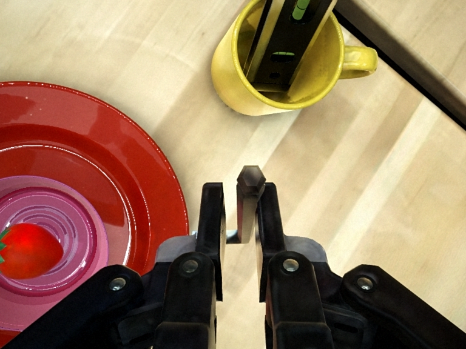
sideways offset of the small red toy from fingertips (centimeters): left 16
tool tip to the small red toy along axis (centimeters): 11
